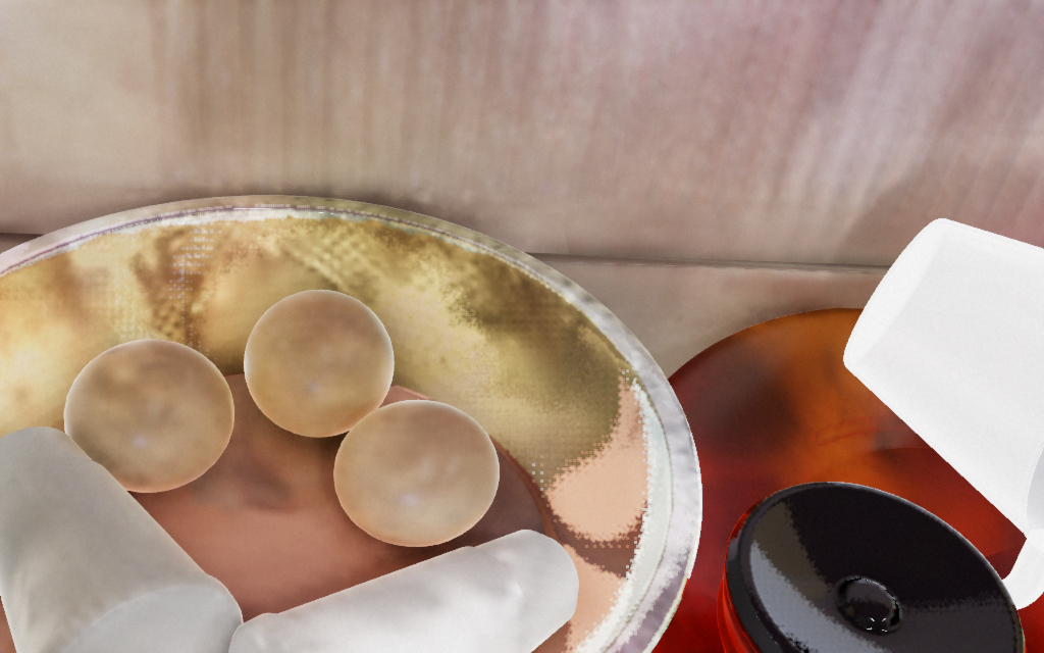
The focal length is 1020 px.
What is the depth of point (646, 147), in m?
0.311
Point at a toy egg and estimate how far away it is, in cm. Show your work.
Position in the image: (331, 354)
Opposite edges: (259, 408), (377, 316)
Span in the image = √((377 − 259)² + (408 − 316)²) = 150 px
Physical span ≈ 4.0 cm
Distance from the camera = focal length × physical span / span in the image = 1020 × 4.0 / 150 = 27.2 cm
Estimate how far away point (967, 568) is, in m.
0.254
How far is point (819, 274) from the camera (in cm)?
34.5
